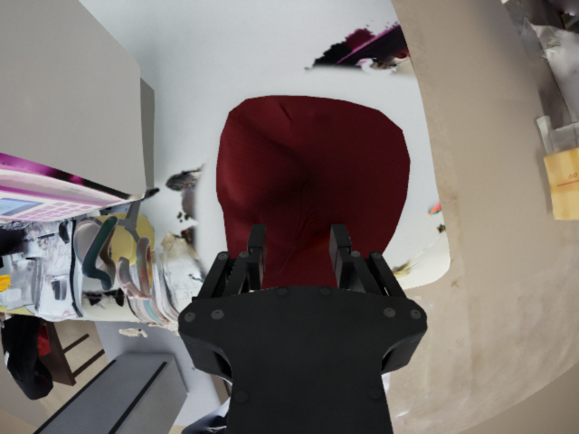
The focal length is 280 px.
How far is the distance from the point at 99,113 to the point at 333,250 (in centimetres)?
16.5

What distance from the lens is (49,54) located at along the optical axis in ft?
0.274

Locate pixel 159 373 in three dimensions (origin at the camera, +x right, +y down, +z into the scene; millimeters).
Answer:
(-351, 424, 611)

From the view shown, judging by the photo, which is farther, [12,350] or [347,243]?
[12,350]

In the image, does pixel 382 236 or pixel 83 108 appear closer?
pixel 83 108

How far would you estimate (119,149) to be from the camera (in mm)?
165

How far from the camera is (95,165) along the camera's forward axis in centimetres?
13.4

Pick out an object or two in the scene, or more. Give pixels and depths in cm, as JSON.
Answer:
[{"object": "black garments", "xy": [36, 377], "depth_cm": 49.7}]

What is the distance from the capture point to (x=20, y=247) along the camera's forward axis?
0.773ft

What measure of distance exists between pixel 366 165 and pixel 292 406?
0.219 m

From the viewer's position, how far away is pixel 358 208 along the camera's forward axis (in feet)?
0.801

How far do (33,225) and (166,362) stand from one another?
61.0 centimetres

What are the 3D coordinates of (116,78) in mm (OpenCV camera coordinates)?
(-126, -101, 157)

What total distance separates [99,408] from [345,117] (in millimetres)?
755

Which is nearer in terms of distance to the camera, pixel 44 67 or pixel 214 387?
pixel 44 67

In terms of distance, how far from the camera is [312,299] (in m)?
0.097

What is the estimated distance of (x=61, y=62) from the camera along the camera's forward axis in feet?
0.309

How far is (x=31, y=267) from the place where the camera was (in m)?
0.216
